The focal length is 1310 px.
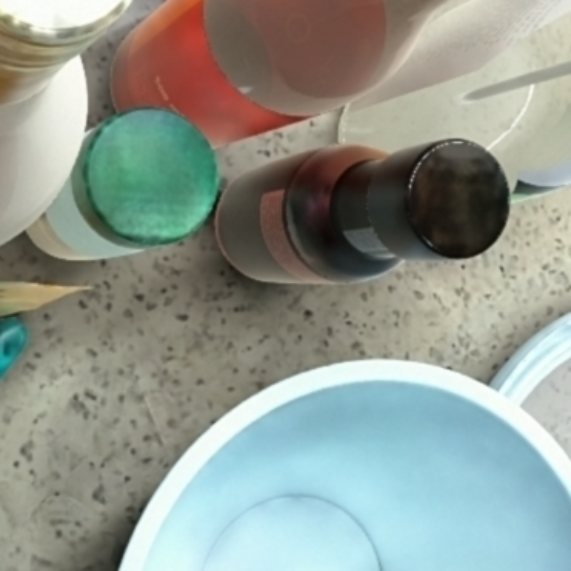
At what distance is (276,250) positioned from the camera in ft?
1.448

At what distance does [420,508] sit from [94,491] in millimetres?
125

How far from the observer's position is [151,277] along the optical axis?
493mm

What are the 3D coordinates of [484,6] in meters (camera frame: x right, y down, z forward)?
(0.070, -0.099, 0.462)

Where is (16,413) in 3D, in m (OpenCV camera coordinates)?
(-0.098, 0.046, 0.473)

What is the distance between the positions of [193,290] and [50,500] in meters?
0.094

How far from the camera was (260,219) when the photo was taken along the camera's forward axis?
0.446 metres

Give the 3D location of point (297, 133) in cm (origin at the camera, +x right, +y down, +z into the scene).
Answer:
(0.5, -6.0, 51.6)

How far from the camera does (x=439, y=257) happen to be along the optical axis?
1.195 ft

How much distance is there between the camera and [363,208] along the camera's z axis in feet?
1.267

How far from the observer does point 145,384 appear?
1.612ft

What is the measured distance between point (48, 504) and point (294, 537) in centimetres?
9.7

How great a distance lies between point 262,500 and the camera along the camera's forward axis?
1.652 ft

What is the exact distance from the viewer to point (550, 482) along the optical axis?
0.469 metres

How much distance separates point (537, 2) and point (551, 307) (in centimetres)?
17.2

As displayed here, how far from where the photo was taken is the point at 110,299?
1.597ft
